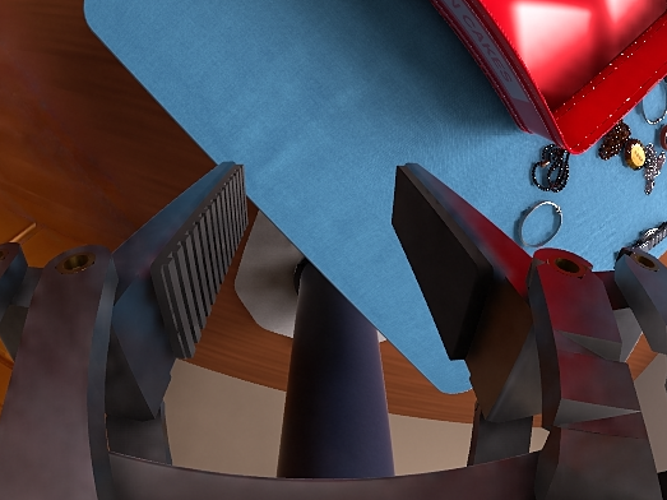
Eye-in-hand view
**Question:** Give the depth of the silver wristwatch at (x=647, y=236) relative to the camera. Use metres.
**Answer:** 0.294m

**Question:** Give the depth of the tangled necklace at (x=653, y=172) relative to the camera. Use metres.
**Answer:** 0.258m

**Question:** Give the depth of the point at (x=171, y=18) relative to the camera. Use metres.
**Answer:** 0.203m

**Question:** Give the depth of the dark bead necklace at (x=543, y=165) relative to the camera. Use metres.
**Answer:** 0.260m

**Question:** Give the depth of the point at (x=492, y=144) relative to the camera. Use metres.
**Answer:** 0.258m

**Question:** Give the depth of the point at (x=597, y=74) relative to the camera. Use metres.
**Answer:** 0.220m

